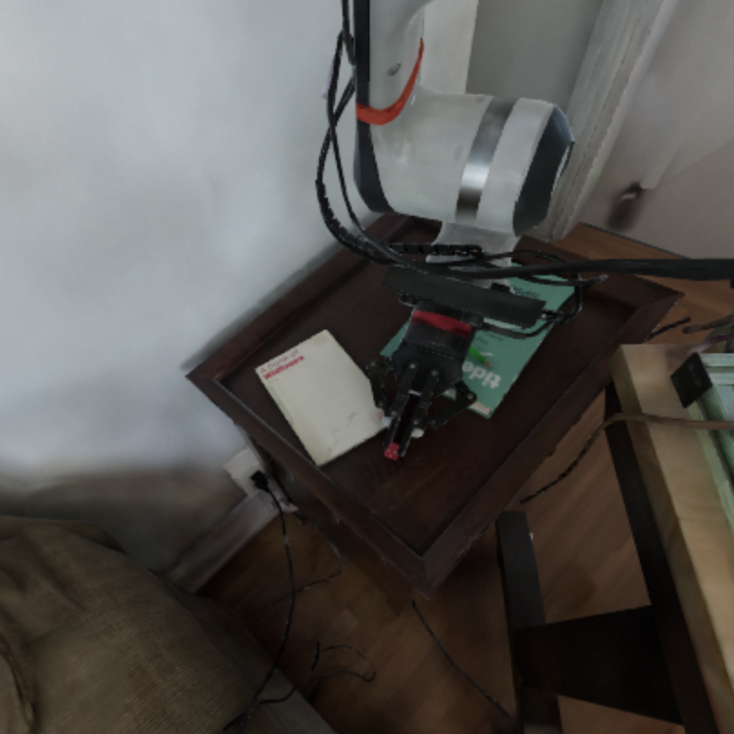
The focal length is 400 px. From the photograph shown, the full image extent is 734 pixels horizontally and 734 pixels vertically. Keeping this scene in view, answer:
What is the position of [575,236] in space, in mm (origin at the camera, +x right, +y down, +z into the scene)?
(734, -432, 1773)

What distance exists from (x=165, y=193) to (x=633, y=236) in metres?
1.711

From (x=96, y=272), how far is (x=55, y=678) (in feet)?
1.366

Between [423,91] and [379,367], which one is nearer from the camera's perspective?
[423,91]

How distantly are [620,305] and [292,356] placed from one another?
448 millimetres

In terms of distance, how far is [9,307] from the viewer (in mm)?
370

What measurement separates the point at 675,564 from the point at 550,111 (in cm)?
38.8

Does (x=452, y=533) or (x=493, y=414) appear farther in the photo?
(x=493, y=414)

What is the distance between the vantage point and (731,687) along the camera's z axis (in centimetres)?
30.1

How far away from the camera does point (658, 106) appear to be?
4.868 ft

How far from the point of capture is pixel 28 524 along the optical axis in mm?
404

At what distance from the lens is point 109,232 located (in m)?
0.425

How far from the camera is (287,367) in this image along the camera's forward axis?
1.890 ft

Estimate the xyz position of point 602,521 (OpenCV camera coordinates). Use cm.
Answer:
(58.0, 42.1, 108.4)

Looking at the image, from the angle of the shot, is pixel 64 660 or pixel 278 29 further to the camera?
pixel 278 29

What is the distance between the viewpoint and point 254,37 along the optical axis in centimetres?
47.4

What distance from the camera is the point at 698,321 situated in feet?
4.873
